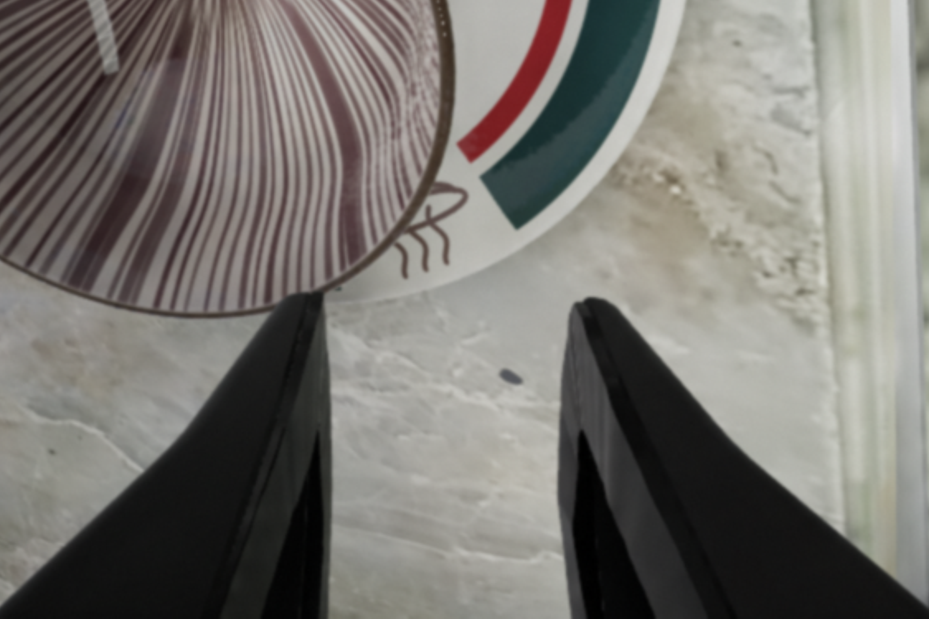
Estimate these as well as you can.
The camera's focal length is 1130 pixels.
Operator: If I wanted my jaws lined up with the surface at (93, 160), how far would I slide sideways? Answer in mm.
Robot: left: 66 millimetres
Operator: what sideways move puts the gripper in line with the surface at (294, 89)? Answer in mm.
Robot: left: 27 millimetres
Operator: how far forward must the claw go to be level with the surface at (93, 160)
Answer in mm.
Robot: 91 millimetres
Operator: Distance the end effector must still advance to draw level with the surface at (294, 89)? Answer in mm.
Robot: 94 millimetres
